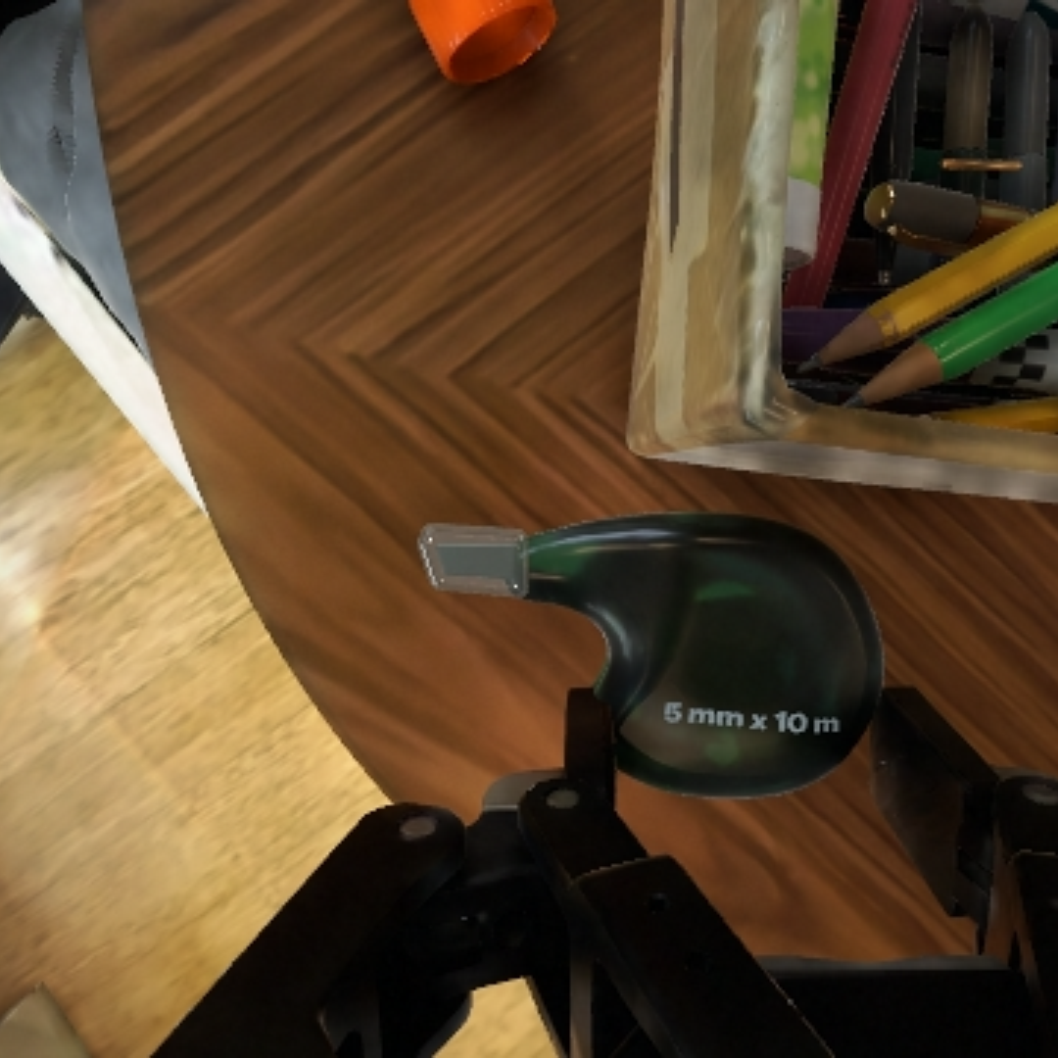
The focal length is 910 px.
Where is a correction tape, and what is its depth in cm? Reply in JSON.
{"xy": [777, 627], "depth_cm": 15.5}
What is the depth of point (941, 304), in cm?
14.9
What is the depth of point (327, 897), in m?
0.099
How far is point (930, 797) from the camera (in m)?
0.140
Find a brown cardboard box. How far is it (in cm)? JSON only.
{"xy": [727, 154], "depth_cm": 12.3}
